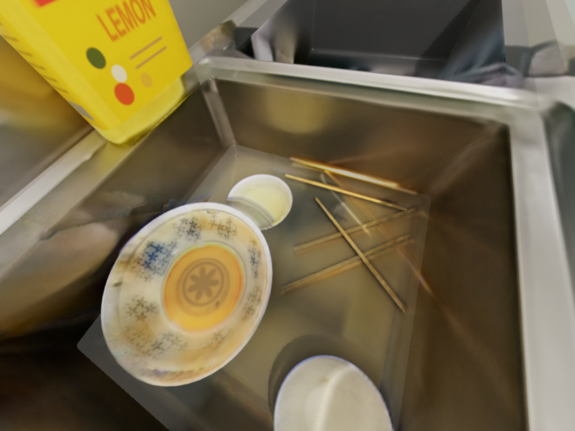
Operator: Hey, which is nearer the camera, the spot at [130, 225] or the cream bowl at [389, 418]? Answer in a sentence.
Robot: The cream bowl at [389, 418] is the nearer one.
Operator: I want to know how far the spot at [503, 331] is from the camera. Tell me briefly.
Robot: 16.1 centimetres, roughly.
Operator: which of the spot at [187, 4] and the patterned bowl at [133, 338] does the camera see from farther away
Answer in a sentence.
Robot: It would be the spot at [187, 4].
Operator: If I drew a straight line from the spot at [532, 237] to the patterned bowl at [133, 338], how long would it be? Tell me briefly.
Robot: About 43.4 centimetres.
